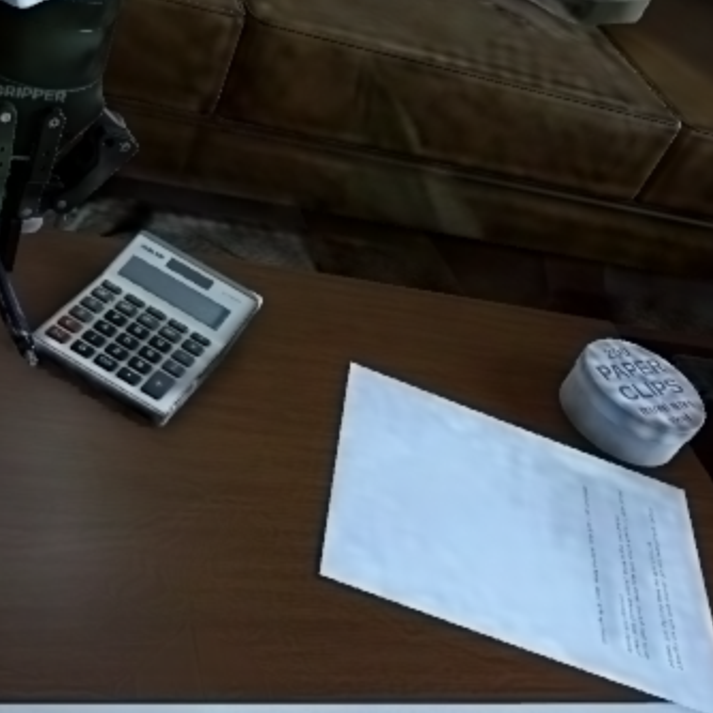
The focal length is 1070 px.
Question: What's the camera depth reading for the white paper sheet at pixel (x=605, y=592)? In millimeters, please.
Answer: 712 mm

Question: What is the depth value of the white round container at pixel (x=622, y=449)? In millimeters, please.
Answer: 835 mm

Question: I'd like to know the distance between the white round container at pixel (x=622, y=449) and the white paper sheet at pixel (x=605, y=592). In millimeters, please.
Answer: 154 mm

